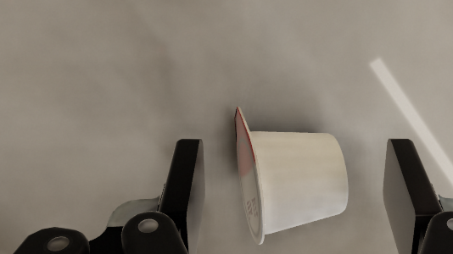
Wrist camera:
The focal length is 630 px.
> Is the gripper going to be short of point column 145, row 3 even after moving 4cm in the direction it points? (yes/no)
no
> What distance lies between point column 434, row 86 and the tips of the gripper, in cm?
Something like 5.1cm.
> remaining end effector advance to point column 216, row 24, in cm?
About 1.7cm.
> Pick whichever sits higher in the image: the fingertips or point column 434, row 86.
In the image, point column 434, row 86 appears higher than the fingertips.
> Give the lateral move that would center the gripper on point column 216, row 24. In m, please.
Should be 0.022m to the left.
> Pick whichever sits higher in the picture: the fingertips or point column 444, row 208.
In the picture, the fingertips appear higher than point column 444, row 208.
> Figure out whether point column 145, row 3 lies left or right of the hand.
My answer: left.
